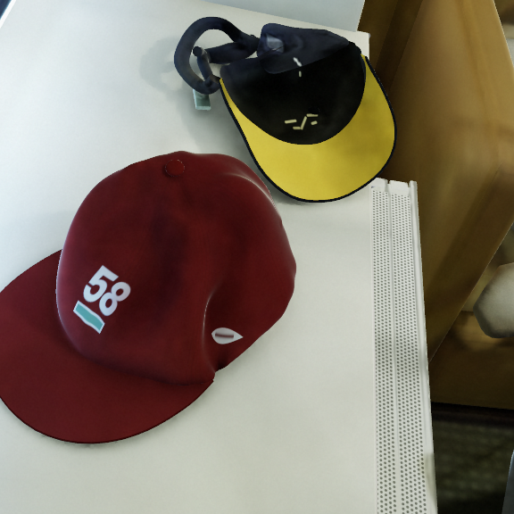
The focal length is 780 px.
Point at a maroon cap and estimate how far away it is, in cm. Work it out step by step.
Location: (132, 288)
Edge pixels: (17, 417), (262, 180)
Size in the image = √((262 − 17)² + (417 − 180)²) = 341 px
True size ≈ 26.5 cm
Distance from the camera = focal length × true size / size in the image = 780 × 26.5 / 341 = 60.6 cm
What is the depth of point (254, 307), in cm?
64.7
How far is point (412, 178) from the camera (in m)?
1.455
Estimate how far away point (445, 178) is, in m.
1.272
